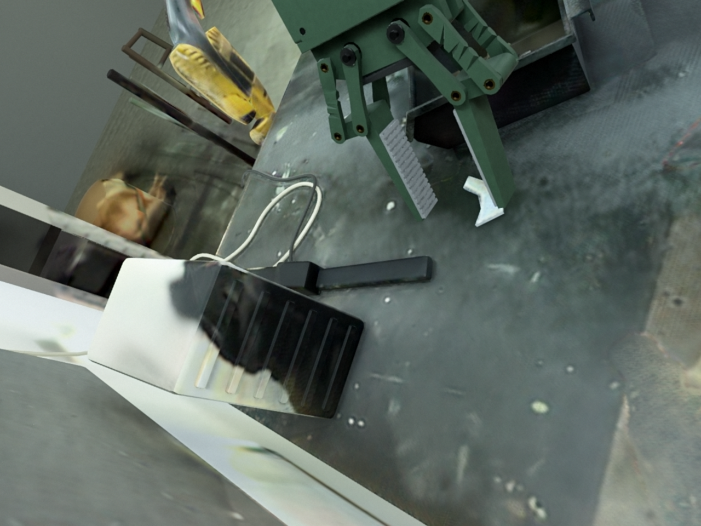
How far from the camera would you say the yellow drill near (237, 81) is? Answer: 683 mm
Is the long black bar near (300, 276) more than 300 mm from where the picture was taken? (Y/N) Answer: Y
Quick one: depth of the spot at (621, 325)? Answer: 349 mm
